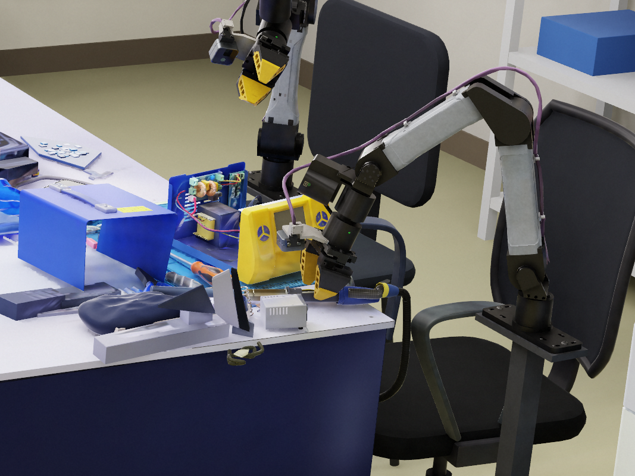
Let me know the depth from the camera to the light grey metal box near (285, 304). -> 4.05 m.
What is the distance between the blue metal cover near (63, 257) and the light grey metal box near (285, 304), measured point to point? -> 0.40 m.
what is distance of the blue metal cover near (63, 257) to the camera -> 4.12 m.
